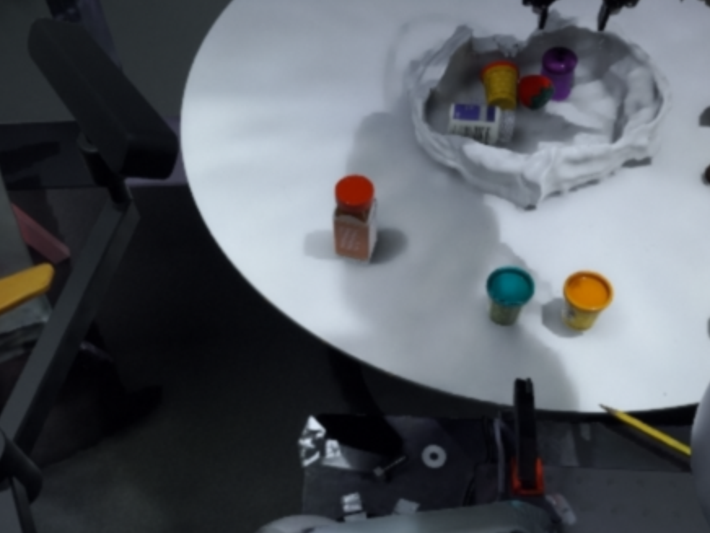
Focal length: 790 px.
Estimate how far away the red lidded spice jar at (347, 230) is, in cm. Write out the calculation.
Physical span ≈ 5.0 cm
Opposite edges: (333, 230), (375, 230)
Span in pixels = 375 − 333 = 42 px
Distance = focal length × physical span ÷ span in pixels = 790 × 5.0 ÷ 42 = 94.0 cm
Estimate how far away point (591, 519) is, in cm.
65.1
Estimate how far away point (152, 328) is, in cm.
179.6
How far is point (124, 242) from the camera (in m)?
0.558
